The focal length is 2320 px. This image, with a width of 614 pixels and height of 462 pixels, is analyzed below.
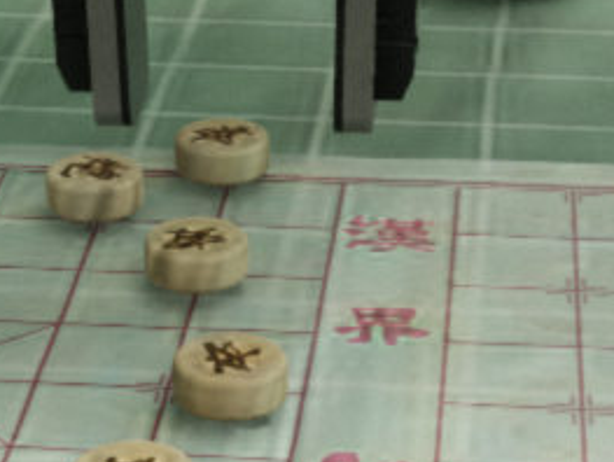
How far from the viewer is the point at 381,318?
1.787ft

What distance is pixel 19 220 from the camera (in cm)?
59.4

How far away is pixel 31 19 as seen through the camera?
73.5cm

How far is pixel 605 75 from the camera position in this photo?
2.263 feet

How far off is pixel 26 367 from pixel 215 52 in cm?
20.8

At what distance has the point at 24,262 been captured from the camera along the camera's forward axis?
57.1cm

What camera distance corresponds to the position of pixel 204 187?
0.61 metres

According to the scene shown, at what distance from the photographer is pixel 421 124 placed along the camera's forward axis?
655 millimetres

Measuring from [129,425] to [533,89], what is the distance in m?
0.23

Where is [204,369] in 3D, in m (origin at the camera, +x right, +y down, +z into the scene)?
(-0.022, 0.030, 0.496)

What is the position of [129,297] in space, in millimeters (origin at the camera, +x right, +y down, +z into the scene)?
(-42, 16, 554)

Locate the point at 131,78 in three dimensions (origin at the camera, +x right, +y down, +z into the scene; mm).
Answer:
(-31, -27, 413)

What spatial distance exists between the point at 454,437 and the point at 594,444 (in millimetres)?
29

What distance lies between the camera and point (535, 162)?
62.9cm

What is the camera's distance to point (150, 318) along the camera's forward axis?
0.54 metres
